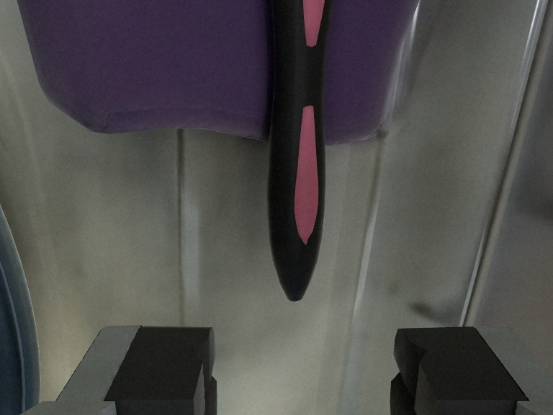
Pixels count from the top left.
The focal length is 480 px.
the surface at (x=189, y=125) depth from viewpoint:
9.7 centimetres
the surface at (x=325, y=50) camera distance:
9.3 centimetres
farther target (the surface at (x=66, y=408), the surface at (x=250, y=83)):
the surface at (x=250, y=83)
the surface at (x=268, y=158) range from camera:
10.3 centimetres
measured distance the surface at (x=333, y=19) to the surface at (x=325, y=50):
1.3 centimetres
